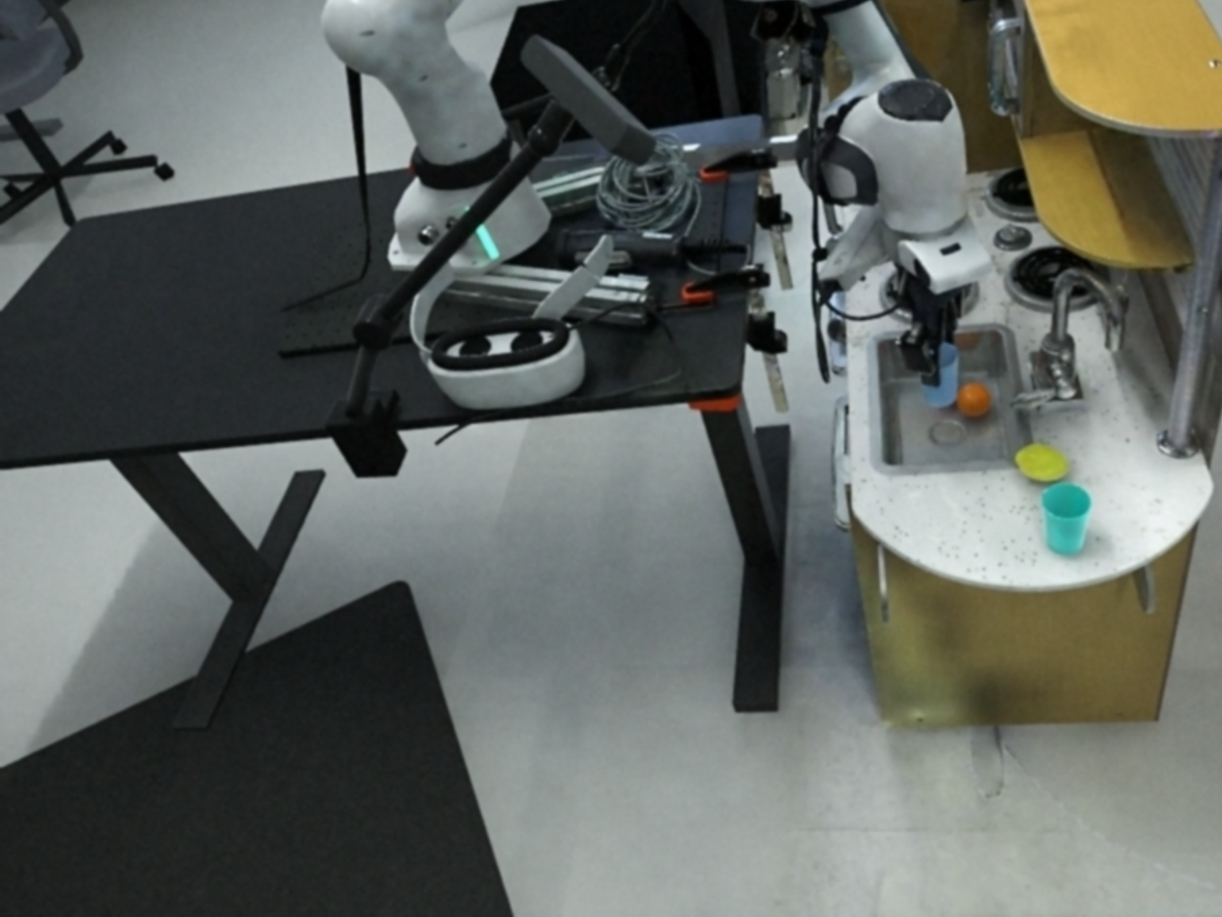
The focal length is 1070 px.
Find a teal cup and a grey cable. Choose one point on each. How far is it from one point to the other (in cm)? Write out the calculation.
Teal cup: at (1059, 526), depth ≈ 108.6 cm
Grey cable: at (679, 182), depth ≈ 142.8 cm
Gap across the image ≈ 57.2 cm
Depth gap = 142.8 - 108.6 = 34.2 cm
Straight-line distance = √(gap across the image² + depth gap²) = √(57.2² + 34.2²) = 66.6 cm
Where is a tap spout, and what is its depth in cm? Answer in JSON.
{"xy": [1116, 327], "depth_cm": 113.1}
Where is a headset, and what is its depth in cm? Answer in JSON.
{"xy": [536, 359], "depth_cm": 120.0}
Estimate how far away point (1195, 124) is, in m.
0.902
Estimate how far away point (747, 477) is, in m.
1.686
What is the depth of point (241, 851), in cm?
169.5
